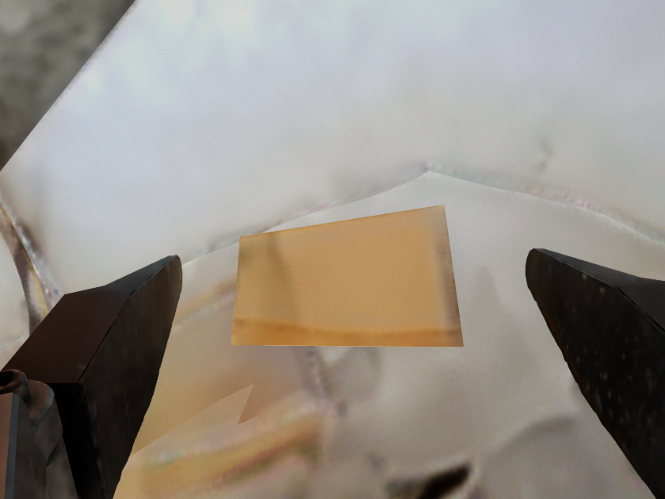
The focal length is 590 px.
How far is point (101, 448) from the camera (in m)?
0.08
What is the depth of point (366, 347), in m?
0.14
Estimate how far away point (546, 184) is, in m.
0.17
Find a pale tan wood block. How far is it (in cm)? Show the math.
Location: (390, 262)
Opposite edges: (236, 276), (453, 276)
Apparent size = 453 − 236 = 217 px
Physical size ≈ 4.9 cm
Depth = focal length × physical size / apparent size = 590 × 4.9 / 217 = 13.3 cm
